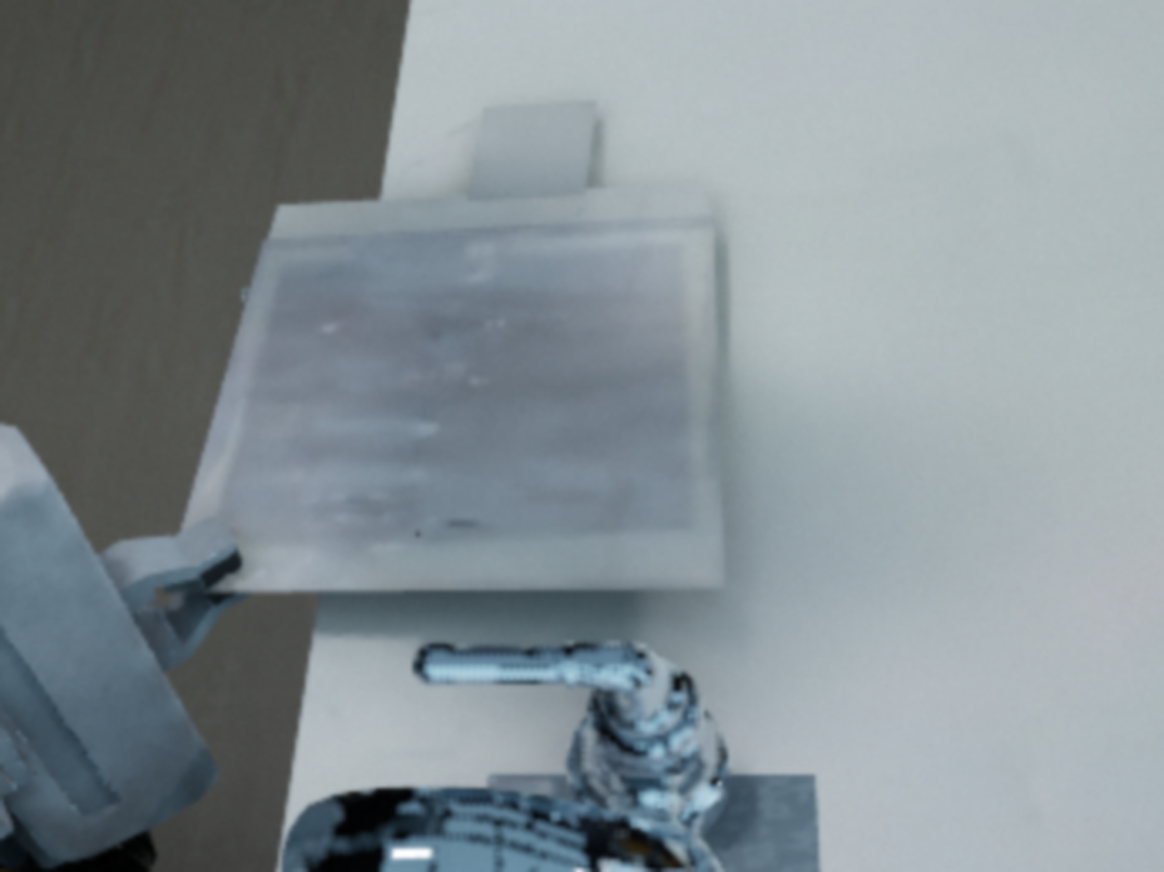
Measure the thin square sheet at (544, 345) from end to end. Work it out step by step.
Physical size ~ 19.7 cm
Opposite edges: (235, 348), (717, 344)
Size in pixels = sqrt((717 - 235)**2 + (348 - 344)**2) = 482 px
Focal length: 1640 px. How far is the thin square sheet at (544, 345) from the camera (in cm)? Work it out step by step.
Distance from the camera = focal length * physical size / size in pixels = 1640 * 19.7 / 482 = 67.0 cm
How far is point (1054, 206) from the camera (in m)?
0.672
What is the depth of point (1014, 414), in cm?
62.1
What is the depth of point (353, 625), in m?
0.614
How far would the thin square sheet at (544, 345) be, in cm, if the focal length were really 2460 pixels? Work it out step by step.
Distance from the camera = focal length * physical size / size in pixels = 2460 * 19.7 / 482 = 100.5 cm
